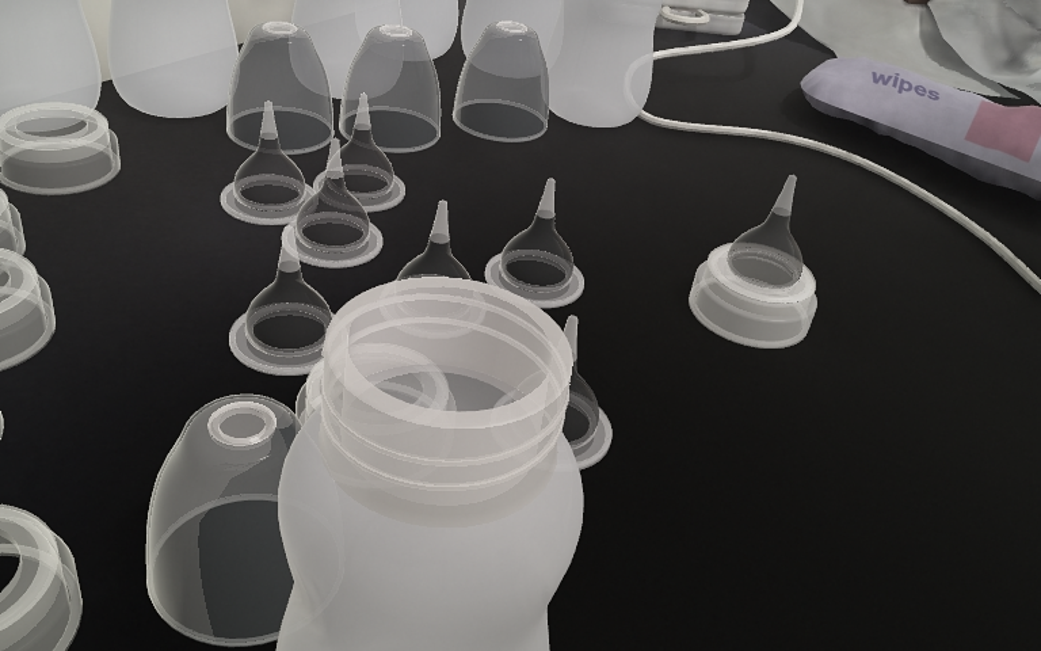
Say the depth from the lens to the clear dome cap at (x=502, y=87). about 0.429 m
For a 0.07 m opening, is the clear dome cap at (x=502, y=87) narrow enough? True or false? true
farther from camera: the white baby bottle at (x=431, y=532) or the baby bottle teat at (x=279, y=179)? the baby bottle teat
